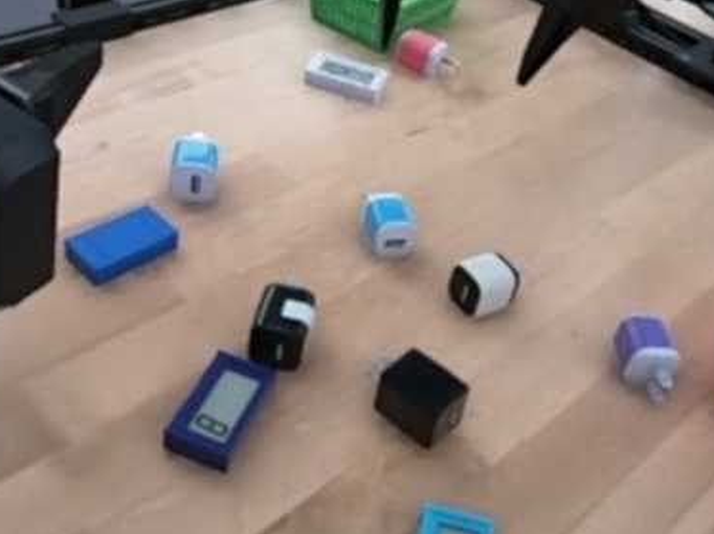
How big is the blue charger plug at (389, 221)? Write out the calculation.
Physical span ≈ 4.1 cm
Opposite edges: (389, 193), (389, 255)
Apparent span = 255 − 193 = 62 px
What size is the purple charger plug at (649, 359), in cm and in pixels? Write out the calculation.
Physical span ≈ 4.4 cm
Opposite edges: (630, 316), (660, 384)
Apparent span = √((660 − 630)² + (384 − 316)²) = 74 px
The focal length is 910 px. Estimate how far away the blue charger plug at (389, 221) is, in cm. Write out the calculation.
Depth = focal length × physical span ÷ apparent span = 910 × 4.1 ÷ 62 = 60.2 cm
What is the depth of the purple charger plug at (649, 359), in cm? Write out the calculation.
Depth = focal length × physical span ÷ apparent span = 910 × 4.4 ÷ 74 = 54.1 cm
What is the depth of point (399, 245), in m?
0.583
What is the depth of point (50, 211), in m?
0.258
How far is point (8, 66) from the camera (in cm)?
69.4
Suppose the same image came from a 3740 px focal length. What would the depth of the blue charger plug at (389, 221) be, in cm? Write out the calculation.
Depth = focal length × physical span ÷ apparent span = 3740 × 4.1 ÷ 62 = 247.3 cm
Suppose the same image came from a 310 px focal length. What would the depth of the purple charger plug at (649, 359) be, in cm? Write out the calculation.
Depth = focal length × physical span ÷ apparent span = 310 × 4.4 ÷ 74 = 18.4 cm
